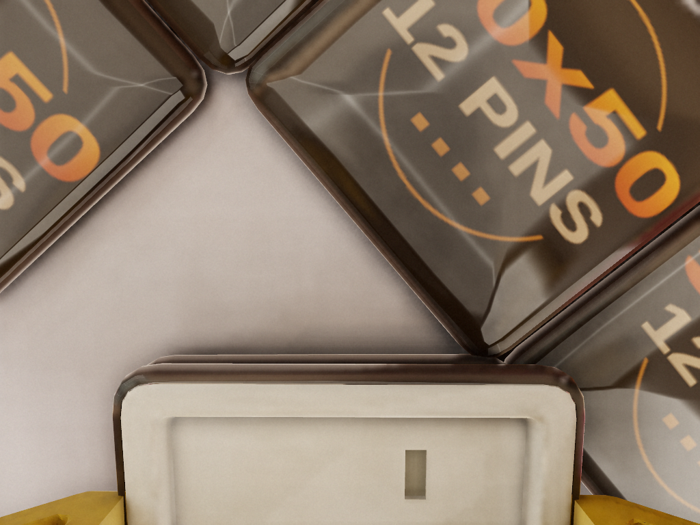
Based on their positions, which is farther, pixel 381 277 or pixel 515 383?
pixel 381 277

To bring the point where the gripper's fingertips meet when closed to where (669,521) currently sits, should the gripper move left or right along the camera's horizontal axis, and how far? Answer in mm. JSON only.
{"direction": "right", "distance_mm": 33}

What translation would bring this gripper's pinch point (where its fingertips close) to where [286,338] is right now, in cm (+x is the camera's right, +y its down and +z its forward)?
(-0.9, -2.1, 1.8)

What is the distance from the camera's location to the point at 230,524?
9.3 cm

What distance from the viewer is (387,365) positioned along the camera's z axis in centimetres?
8.8

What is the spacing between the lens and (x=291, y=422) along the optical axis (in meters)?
0.090

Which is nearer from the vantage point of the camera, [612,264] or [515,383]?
[515,383]

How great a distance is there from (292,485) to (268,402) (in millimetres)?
12

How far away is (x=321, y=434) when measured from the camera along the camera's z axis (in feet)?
0.296

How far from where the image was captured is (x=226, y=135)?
0.354 ft

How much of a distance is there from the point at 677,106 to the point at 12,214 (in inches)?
3.30

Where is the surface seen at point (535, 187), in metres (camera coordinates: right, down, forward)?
(0.023, -0.009, 0.102)

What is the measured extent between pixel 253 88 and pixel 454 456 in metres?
0.050

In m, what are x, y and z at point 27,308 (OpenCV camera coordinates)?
(-0.044, 0.006, 0.113)

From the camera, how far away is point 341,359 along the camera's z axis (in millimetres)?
108

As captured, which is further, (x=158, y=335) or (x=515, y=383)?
(x=158, y=335)

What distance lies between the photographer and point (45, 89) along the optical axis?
0.100m

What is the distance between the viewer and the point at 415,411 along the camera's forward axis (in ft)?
0.283

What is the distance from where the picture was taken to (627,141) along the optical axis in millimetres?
101

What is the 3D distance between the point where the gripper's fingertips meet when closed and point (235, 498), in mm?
14

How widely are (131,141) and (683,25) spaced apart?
69 mm

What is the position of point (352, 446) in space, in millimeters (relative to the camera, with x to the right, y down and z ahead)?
(0, 20, 91)

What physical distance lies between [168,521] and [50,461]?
0.113 feet

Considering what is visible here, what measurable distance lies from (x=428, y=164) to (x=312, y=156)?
15mm
